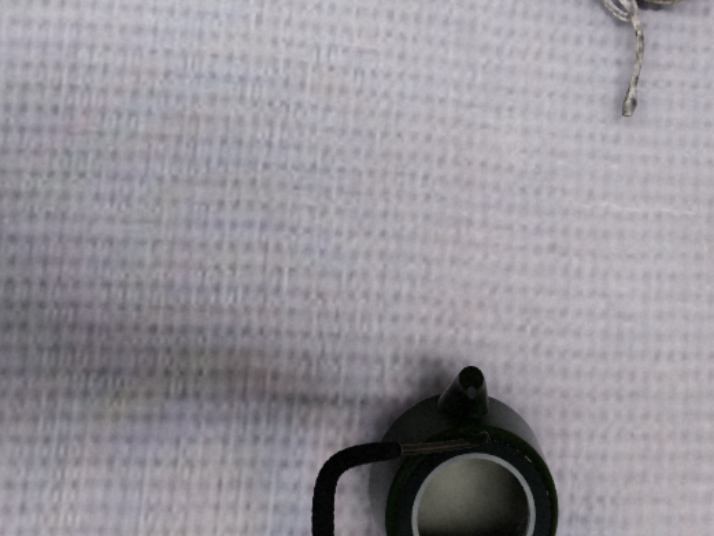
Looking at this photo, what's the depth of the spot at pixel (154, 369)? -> 344mm
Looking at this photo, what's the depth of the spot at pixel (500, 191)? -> 341mm
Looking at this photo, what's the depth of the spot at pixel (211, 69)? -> 345mm
